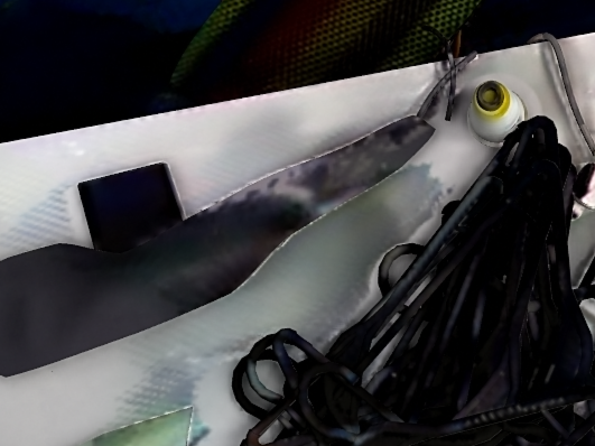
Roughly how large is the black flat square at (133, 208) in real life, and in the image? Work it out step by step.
True span ≈ 10.2 cm
Endpoints: (86, 221), (179, 196)
Span in the image = √((179 − 86)² + (221 − 196)²) = 96 px
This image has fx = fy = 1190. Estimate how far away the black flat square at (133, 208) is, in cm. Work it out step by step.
Distance = focal length × true span ÷ span in the image = 1190 × 10.2 ÷ 96 = 126.4 cm
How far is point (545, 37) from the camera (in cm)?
122.8
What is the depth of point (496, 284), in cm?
117.5
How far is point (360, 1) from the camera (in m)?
1.47
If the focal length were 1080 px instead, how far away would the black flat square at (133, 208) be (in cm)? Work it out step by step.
Distance = focal length × true span ÷ span in the image = 1080 × 10.2 ÷ 96 = 114.8 cm
